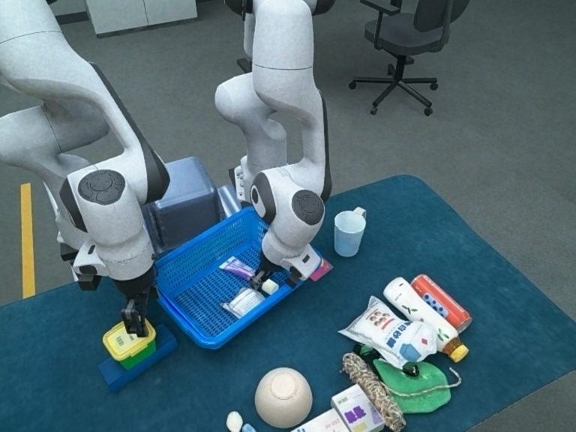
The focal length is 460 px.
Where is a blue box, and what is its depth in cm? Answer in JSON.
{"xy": [120, 376], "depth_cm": 93.0}
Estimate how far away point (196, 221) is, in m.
1.404
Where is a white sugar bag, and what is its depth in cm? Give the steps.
Position in the image: (379, 321)
Edge pixels: (361, 315), (428, 355)
Size in pixels = √((428 - 361)² + (355 - 315)²) = 78 px
Physical size ≈ 17.1 cm
Depth = focal length · physical size / size in pixels = 460 · 17.1 / 78 = 100.8 cm
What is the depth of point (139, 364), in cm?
95.5
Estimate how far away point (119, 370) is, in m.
0.938
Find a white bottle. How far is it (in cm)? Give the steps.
Position in the image: (446, 334)
Edge pixels: (390, 282), (455, 349)
Size in pixels = √((455 - 390)² + (349 - 282)²) = 93 px
Physical size ≈ 20.3 cm
Depth = focal length · physical size / size in pixels = 460 · 20.3 / 93 = 100.4 cm
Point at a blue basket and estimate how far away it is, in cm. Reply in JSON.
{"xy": [198, 336], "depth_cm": 92.8}
